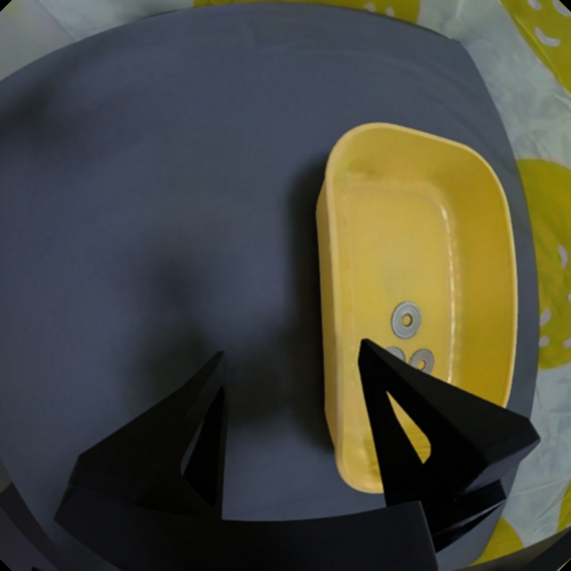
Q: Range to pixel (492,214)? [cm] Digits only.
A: 17.8
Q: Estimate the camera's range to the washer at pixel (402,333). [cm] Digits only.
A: 21.2
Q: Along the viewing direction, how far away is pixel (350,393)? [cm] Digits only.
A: 20.5
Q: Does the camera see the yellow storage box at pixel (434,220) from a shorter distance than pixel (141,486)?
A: No.
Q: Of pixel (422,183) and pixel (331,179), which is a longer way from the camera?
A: pixel (422,183)
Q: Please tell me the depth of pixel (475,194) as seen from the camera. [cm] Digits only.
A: 18.8
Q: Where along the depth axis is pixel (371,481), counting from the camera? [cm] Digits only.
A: 14.9
